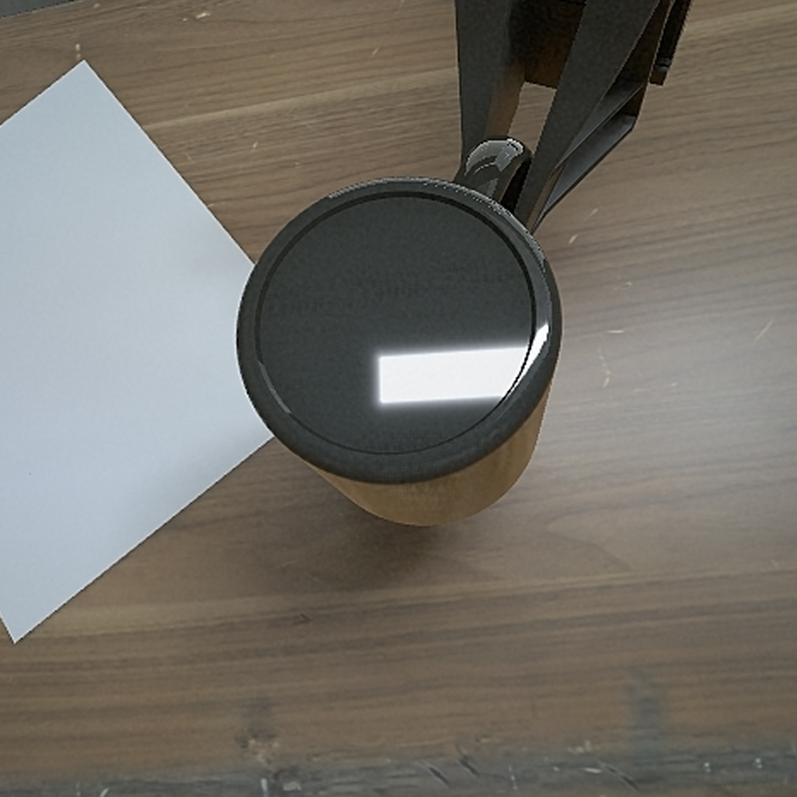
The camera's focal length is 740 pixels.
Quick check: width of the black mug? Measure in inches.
The estimated width of the black mug is 3.5 inches.
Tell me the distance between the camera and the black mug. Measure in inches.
The depth of the black mug is 8.0 inches.
